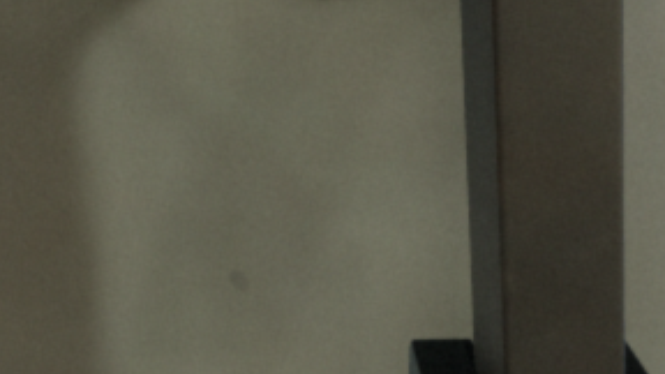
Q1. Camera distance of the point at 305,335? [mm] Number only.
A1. 206

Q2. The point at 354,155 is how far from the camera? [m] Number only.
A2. 0.199

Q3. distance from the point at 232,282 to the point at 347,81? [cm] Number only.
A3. 3.2

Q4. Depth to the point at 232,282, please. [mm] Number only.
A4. 202

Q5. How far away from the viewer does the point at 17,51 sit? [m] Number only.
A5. 0.192

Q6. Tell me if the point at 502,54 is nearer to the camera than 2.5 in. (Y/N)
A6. N

